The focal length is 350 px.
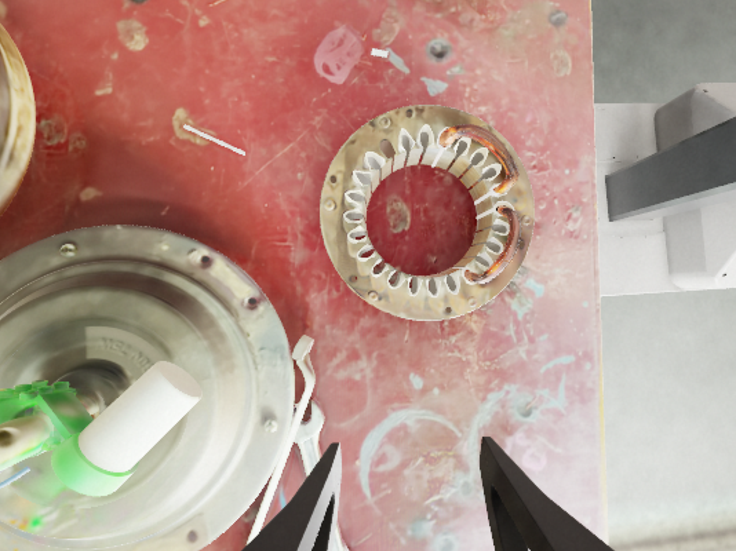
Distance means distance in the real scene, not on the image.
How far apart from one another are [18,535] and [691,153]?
0.97 metres

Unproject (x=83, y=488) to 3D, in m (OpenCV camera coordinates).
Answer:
(-0.117, 0.088, 0.156)

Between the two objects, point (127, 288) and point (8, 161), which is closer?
point (127, 288)

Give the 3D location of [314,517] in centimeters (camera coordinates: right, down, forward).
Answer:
(-1.3, 6.3, 9.3)

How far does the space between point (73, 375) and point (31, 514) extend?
0.237ft

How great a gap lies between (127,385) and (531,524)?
0.20 m

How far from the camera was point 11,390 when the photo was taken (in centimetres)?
16.6

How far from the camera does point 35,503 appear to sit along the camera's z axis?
0.633 feet

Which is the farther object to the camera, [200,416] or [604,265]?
[604,265]

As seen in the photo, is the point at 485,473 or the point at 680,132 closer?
the point at 485,473

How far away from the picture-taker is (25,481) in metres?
0.20

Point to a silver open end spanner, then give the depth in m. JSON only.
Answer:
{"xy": [308, 429], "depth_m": 0.261}

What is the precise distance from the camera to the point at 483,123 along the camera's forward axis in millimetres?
225

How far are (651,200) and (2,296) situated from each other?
978mm

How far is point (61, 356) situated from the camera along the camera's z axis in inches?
7.85

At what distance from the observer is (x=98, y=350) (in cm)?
20.1

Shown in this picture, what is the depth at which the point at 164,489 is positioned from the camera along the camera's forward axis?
7.79 inches

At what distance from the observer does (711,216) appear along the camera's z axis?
0.72m

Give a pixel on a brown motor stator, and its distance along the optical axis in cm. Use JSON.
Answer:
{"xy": [410, 132], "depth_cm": 22.7}

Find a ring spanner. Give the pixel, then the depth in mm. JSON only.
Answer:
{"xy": [298, 354], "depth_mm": 245}

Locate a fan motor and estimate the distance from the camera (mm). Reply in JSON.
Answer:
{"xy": [80, 437], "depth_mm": 164}
